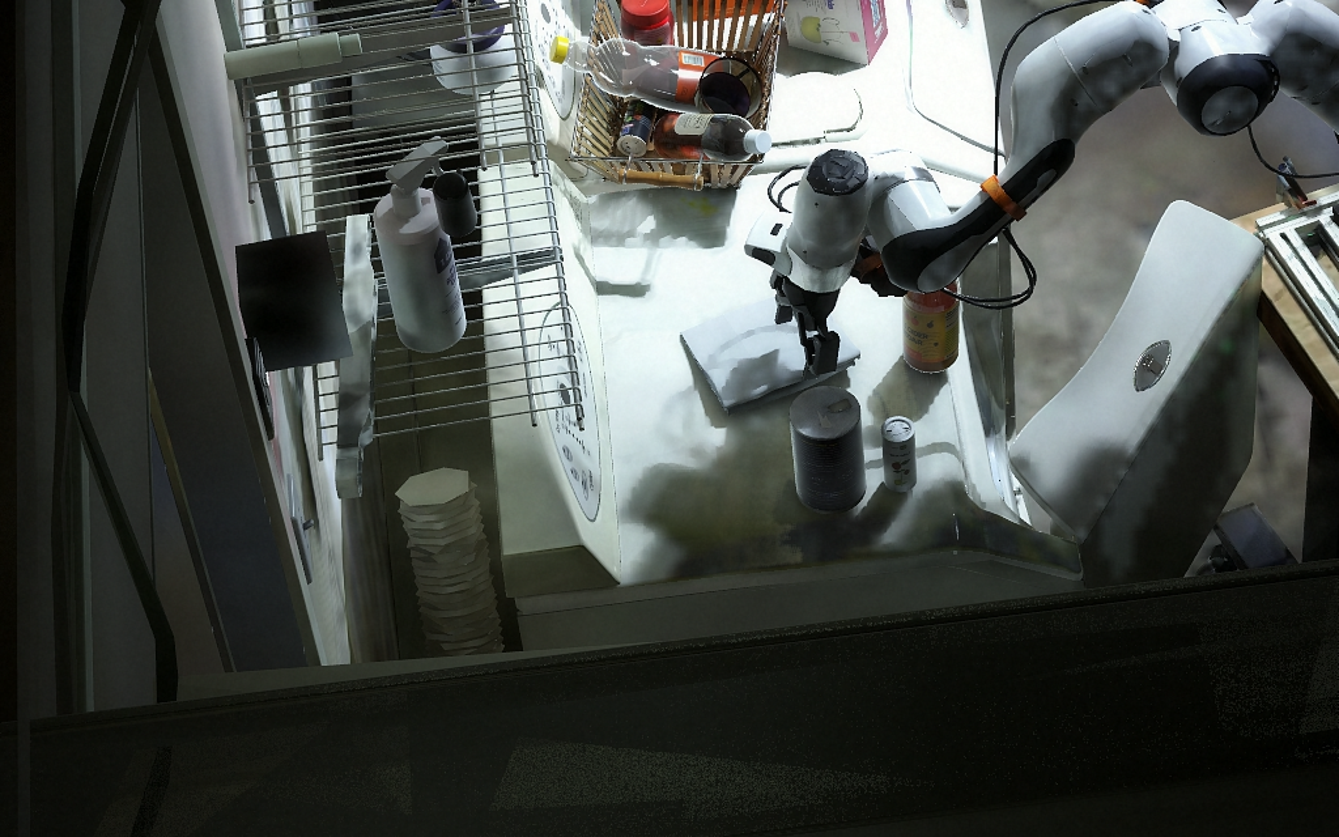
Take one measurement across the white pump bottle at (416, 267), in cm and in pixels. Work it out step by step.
Physical span ≈ 8.0 cm
Edge pixels: (384, 274), (454, 260)
Span in pixels = sqrt((454 - 384)^2 + (274 - 260)^2) = 71 px
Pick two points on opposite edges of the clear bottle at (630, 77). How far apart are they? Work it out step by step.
Physical span ≈ 7.6 cm
Edge pixels: (626, 100), (637, 43)
Span in pixels = sqrt((637 - 626)^2 + (100 - 43)^2) = 58 px
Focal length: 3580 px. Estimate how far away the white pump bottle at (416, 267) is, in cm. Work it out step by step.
Distance = focal length * physical span / span in pixels = 3580 * 8.0 / 71 = 403.4 cm
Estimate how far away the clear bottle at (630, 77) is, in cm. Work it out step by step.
Distance = focal length * physical span / span in pixels = 3580 * 7.6 / 58 = 469.1 cm
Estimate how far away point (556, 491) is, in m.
4.22
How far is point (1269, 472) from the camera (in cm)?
547.9
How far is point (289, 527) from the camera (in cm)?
367.2
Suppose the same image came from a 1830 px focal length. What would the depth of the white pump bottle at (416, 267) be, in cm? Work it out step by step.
Distance = focal length * physical span / span in pixels = 1830 * 8.0 / 71 = 206.2 cm
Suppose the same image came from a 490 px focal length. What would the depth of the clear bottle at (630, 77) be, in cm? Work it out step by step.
Distance = focal length * physical span / span in pixels = 490 * 7.6 / 58 = 64.2 cm
